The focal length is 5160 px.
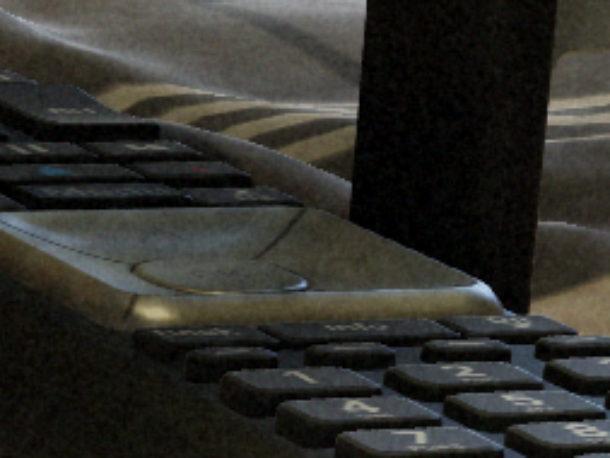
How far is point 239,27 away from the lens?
0.649 m

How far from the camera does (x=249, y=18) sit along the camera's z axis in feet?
2.150

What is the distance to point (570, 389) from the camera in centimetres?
37.3

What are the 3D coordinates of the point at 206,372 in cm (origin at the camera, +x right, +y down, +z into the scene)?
(-0.7, 1.0, 37.0)

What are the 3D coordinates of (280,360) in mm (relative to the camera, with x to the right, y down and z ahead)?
(-2, 10, 377)

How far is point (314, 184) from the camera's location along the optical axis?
55.1cm

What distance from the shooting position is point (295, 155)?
58.2cm

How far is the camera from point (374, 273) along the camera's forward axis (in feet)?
1.338

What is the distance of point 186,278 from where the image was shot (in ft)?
1.324

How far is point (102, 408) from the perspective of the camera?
0.374 metres

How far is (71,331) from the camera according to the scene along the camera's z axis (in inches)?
15.18

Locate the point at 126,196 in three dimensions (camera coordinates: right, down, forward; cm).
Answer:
(-1.5, -0.3, 42.4)
